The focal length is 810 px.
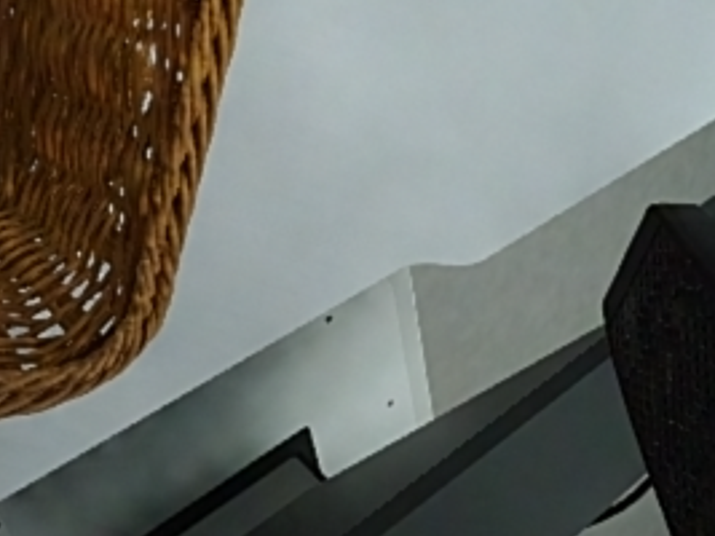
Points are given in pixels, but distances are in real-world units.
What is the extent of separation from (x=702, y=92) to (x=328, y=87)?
32.2cm

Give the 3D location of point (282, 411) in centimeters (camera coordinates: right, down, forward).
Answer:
(-6.6, 11.7, 69.9)

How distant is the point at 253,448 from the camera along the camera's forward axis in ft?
2.279

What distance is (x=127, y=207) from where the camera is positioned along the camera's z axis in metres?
0.244

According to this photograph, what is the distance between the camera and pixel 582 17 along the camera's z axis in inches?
18.19

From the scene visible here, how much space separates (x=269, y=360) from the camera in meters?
0.666

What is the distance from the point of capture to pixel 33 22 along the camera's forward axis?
24.8 cm

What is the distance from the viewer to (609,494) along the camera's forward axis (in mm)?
637

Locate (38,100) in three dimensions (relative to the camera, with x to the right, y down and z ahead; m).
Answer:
(-0.109, -0.057, 0.261)

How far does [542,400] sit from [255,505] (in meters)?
0.274

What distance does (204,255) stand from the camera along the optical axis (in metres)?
0.364

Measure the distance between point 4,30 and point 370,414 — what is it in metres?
0.578

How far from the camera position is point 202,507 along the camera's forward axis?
2.237 feet

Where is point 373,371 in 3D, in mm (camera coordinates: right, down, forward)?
(11, 89, 753)

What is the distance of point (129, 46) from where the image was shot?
9.18 inches

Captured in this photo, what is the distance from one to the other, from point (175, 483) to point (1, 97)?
0.457 m

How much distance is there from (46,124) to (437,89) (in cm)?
21.7
